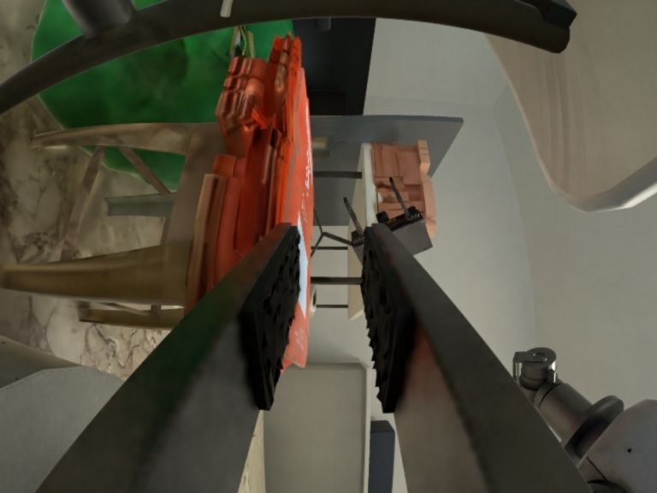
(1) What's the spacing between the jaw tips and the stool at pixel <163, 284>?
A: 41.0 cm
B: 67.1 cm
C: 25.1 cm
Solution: C: 25.1 cm
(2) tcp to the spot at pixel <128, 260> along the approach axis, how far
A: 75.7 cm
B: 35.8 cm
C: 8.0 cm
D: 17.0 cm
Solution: D: 17.0 cm
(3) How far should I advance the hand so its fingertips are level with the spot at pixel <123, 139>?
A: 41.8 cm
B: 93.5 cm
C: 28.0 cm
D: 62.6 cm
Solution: C: 28.0 cm
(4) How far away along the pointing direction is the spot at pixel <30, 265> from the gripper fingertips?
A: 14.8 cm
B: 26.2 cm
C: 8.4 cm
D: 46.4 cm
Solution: A: 14.8 cm
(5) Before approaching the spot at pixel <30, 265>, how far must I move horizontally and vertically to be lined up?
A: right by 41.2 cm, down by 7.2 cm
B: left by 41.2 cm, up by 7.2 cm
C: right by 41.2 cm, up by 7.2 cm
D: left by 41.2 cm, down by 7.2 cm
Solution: D: left by 41.2 cm, down by 7.2 cm
